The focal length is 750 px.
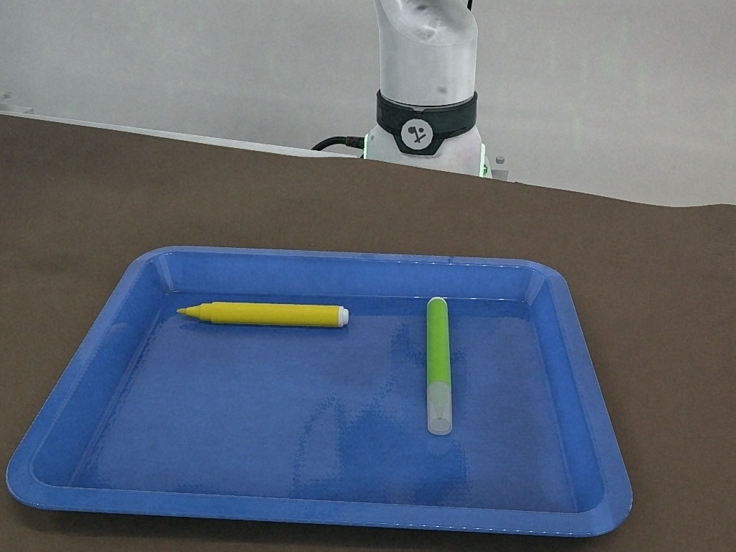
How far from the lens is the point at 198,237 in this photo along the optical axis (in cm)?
67.3

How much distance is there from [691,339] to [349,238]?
0.291 m

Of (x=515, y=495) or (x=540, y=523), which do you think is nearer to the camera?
(x=540, y=523)

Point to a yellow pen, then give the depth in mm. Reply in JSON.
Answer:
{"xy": [208, 310], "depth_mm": 552}

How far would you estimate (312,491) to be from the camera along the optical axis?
42.2 centimetres

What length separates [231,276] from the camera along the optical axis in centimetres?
59.2

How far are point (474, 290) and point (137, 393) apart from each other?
0.259 metres

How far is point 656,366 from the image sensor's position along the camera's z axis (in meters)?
0.519

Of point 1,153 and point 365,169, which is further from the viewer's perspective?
point 1,153

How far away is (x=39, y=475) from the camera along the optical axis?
40.2 centimetres

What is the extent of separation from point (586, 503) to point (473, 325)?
0.177 m

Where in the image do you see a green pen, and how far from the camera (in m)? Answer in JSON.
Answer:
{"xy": [433, 325], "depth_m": 0.531}

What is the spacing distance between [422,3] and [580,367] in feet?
1.615

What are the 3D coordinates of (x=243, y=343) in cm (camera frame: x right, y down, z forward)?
(-8.9, 4.8, 53.8)

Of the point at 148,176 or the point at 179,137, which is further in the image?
the point at 179,137

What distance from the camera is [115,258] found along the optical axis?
0.642 metres

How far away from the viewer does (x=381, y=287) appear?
58.8cm

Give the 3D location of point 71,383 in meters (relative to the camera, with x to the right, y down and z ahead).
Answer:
(-0.179, 0.065, 0.456)

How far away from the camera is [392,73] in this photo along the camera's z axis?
2.759 ft
